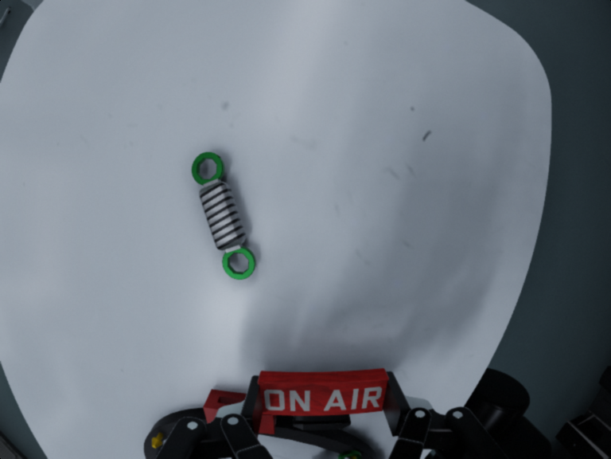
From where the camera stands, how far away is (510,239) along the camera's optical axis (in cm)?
14.2

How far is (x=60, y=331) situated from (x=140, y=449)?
0.148m

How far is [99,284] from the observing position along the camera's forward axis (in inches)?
5.71

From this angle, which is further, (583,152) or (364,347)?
(583,152)

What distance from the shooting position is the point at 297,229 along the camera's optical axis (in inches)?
5.54

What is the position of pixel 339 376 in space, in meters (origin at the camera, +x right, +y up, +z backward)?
(0.019, -0.083, -0.131)

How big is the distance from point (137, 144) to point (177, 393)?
0.177m

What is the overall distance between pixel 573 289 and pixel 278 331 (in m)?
1.790

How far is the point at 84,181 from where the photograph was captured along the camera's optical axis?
137mm

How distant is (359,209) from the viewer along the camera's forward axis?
140 mm

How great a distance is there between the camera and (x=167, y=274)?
144 millimetres

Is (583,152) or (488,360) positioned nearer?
(488,360)

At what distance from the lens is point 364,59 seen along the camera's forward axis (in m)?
0.129

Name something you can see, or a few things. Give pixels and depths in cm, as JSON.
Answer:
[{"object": "spring", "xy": [222, 230], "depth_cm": 12.8}, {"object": "sign", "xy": [285, 390], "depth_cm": 12.6}]

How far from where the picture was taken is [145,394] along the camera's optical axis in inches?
6.14

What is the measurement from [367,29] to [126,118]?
6.39 inches

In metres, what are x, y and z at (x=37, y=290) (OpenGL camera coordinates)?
(-0.247, -0.056, -0.147)
